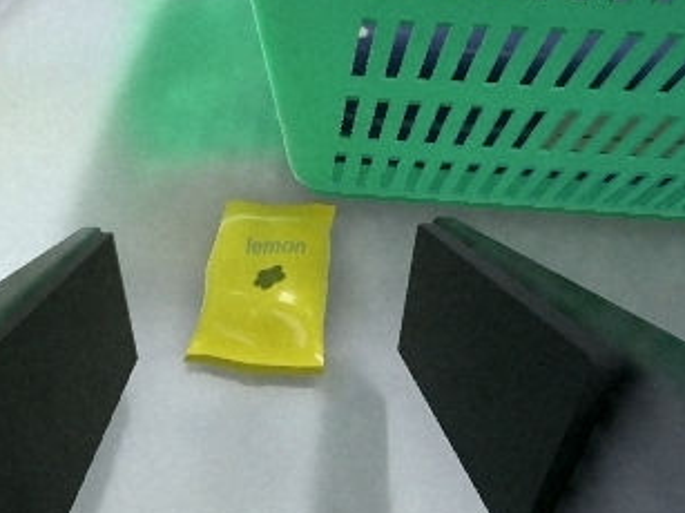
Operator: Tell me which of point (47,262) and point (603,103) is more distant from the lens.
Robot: Point (603,103)
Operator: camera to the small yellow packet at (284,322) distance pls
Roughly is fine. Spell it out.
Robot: Eleven centimetres
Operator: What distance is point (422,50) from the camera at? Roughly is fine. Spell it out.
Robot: Eleven centimetres
